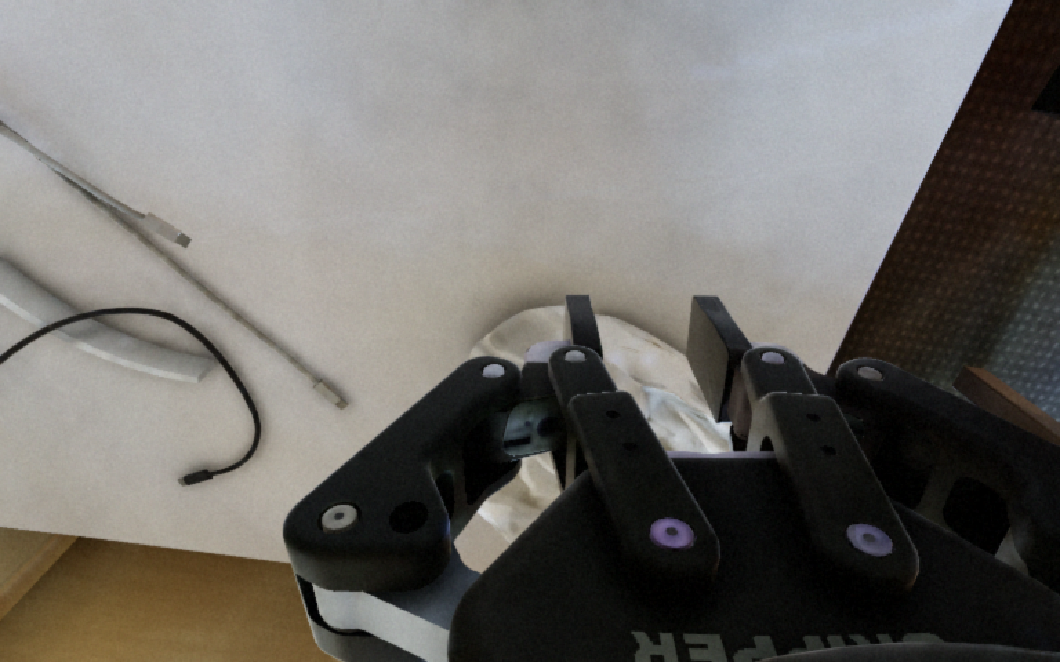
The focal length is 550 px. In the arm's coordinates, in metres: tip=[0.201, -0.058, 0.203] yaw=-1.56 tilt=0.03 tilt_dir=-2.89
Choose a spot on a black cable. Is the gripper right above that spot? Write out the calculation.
Black cable: pixel (11, 350)
Spot straight below the gripper: (588, 184)
Offset right in the image ≈ -0.364 m
Offset up in the image ≈ -0.098 m
Image right, in the arm's axes = (cos(yaw), sin(yaw)) = (cos(-1.56), sin(-1.56)) = (0.011, -1.000)
Image up, in the arm's axes = (-sin(yaw), cos(yaw)) = (1.000, 0.011)
Move = offset right * image right + offset up * image up = -0.364 * (0.011, -1.000) + (-0.098) * (1.000, 0.011) = (-0.102, 0.363) m
Goal = tip + move = (0.201, -0.058) + (-0.102, 0.363) = (0.099, 0.305) m
Distance to move = sqrt((-0.102)^2 + 0.363^2) = 0.377 m
Lined up (within 0.02 m)? 0.377 >= 0.02, so no
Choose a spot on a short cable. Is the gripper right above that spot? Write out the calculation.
Short cable: pixel (163, 229)
Spot straight below the gripper: (588, 184)
Offset right in the image ≈ -0.262 m
Offset up in the image ≈ -0.027 m
Image right, in the arm's axes = (cos(yaw), sin(yaw)) = (cos(-1.56), sin(-1.56)) = (0.011, -1.000)
Image up, in the arm's axes = (-sin(yaw), cos(yaw)) = (1.000, 0.011)
Move = offset right * image right + offset up * image up = -0.262 * (0.011, -1.000) + (-0.027) * (1.000, 0.011) = (-0.030, 0.262) m
Goal = tip + move = (0.201, -0.058) + (-0.030, 0.262) = (0.171, 0.204) m
Distance to move = sqrt((-0.030)^2 + 0.262^2) = 0.264 m
Lined up (within 0.02 m)? 0.264 >= 0.02, so no
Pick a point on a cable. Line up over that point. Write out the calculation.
Cable: pixel (322, 386)
Spot straight below the gripper: (588, 184)
Offset right in the image ≈ -0.185 m
Offset up in the image ≈ -0.144 m
Image right, in the arm's axes = (cos(yaw), sin(yaw)) = (cos(-1.56), sin(-1.56)) = (0.011, -1.000)
Image up, in the arm's axes = (-sin(yaw), cos(yaw)) = (1.000, 0.011)
Move = offset right * image right + offset up * image up = -0.185 * (0.011, -1.000) + (-0.144) * (1.000, 0.011) = (-0.146, 0.183) m
Goal = tip + move = (0.201, -0.058) + (-0.146, 0.183) = (0.055, 0.125) m
Distance to move = sqrt((-0.146)^2 + 0.183^2) = 0.234 m
Lined up already (within 0.02 m)? 0.234 >= 0.02, so no
